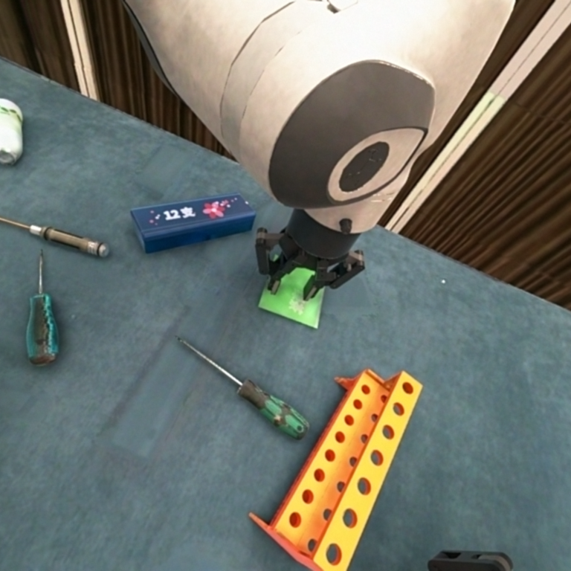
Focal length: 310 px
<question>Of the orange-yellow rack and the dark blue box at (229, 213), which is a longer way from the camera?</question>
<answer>dark blue box</answer>
